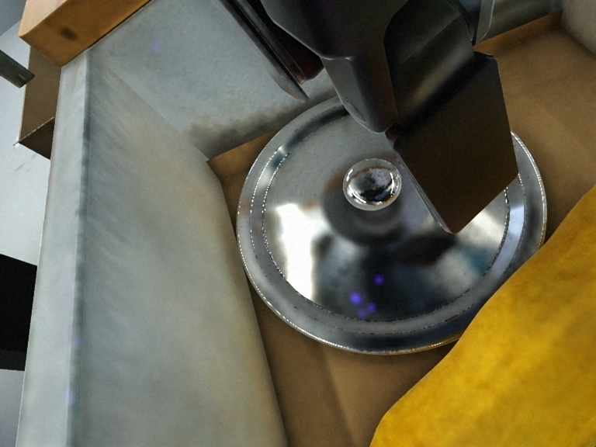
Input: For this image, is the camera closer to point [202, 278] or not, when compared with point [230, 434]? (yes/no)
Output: No.
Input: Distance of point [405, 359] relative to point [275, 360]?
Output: Approximately 1.6 inches.
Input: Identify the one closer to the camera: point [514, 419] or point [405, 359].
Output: Point [514, 419].
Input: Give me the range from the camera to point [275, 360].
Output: Approximately 4.7 inches.
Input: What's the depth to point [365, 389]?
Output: Approximately 4.1 inches.
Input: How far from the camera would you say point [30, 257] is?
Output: Approximately 44.1 inches.
